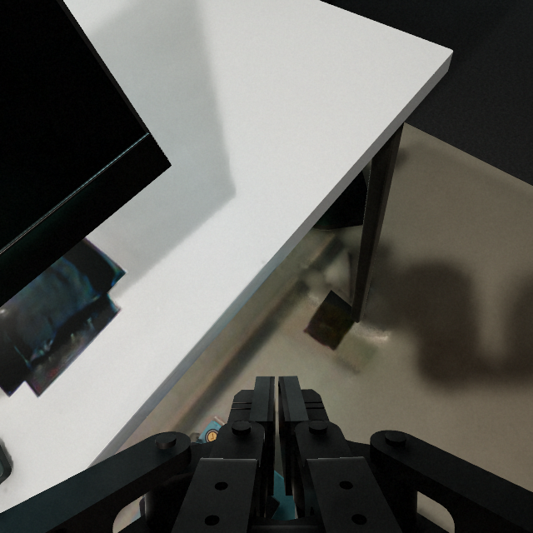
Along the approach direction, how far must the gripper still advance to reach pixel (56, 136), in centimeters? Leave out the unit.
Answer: 7.7
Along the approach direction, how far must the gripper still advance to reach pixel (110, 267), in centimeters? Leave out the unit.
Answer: 27.1
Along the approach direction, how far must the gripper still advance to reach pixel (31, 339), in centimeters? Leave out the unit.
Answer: 24.3
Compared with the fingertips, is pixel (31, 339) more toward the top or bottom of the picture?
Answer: top
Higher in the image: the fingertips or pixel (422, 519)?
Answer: the fingertips
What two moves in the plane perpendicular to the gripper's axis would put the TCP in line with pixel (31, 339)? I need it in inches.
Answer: left by 8.9, down by 1.8
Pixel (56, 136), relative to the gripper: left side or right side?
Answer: left
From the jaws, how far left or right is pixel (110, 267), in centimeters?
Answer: left by 15.9
